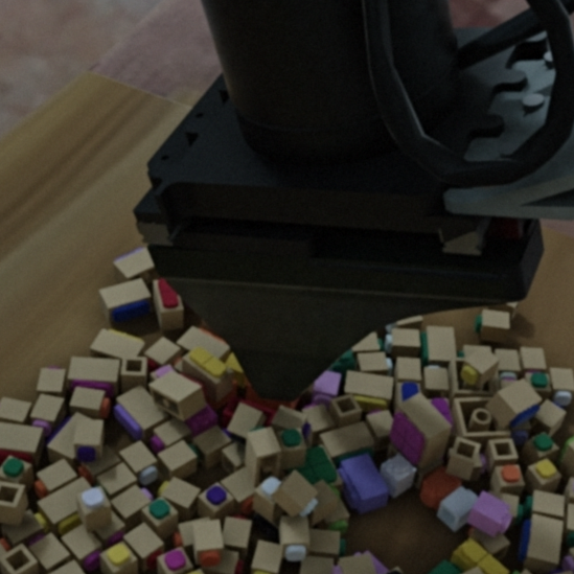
### Where along the depth axis is the point at (72, 504), counting from the camera?
roughly 13.7 in

### Give the depth of the point at (535, 198) relative to the camera.
roughly 9.6 in

### Which has more distance from the camera: the point at (239, 206) or the point at (359, 404)?
the point at (359, 404)

### From the camera's point of view, is the point at (254, 169) more than 6 in away?
yes

### Identify whichever of the point at (176, 337) and the point at (331, 69) lies farther from the camera.
the point at (176, 337)

